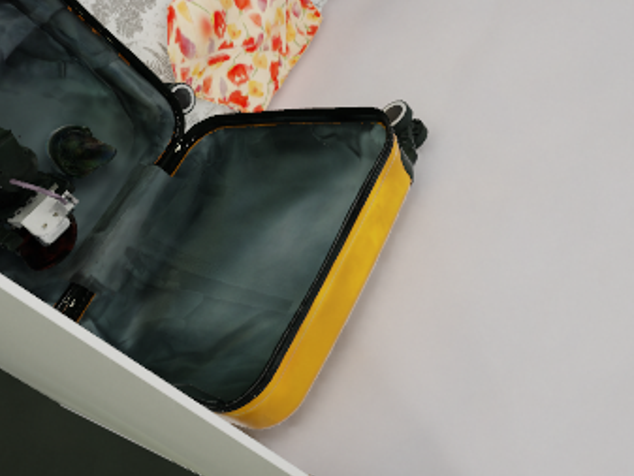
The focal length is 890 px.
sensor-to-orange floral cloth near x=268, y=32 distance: 151 cm
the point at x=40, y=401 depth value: 210 cm
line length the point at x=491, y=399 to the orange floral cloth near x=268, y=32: 88 cm
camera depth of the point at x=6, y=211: 113 cm
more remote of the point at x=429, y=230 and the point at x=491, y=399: the point at x=429, y=230
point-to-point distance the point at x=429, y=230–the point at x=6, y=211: 54 cm
